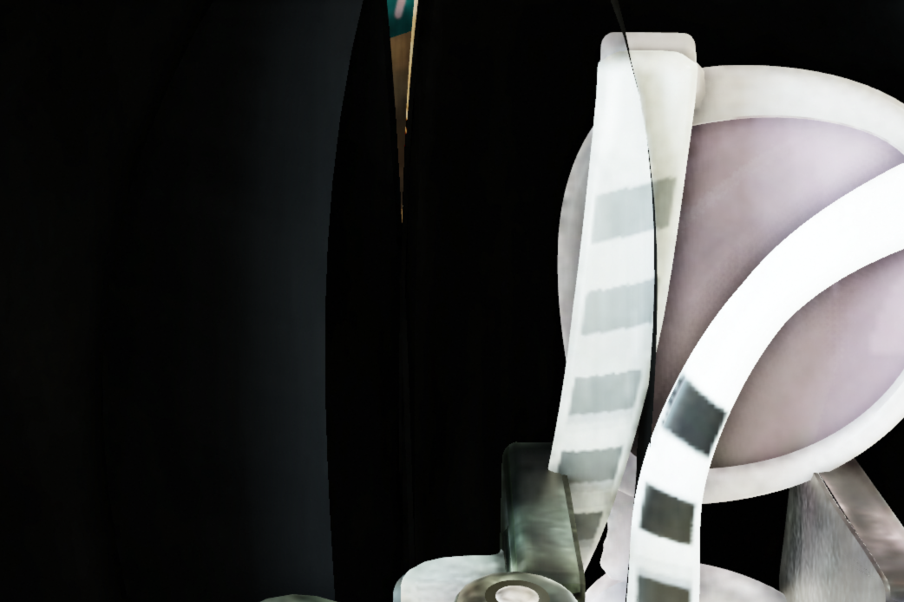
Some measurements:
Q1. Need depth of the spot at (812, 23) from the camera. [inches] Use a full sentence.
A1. The camera sees the spot at (812, 23) at a depth of 6.0 inches.

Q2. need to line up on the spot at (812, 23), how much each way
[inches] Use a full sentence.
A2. Centering the claw on the spot at (812, 23) means moving it 0.5 inches to the right and 2.3 inches up.

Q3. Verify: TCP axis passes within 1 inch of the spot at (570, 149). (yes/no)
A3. No

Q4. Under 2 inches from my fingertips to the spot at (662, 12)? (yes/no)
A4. No

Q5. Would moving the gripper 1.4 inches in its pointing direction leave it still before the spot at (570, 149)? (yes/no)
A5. No

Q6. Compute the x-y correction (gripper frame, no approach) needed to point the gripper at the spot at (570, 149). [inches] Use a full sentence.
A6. To center the spot at (570, 149) on the tool axis, the gripper moves 0.5 inches to the left and 1.7 inches up.

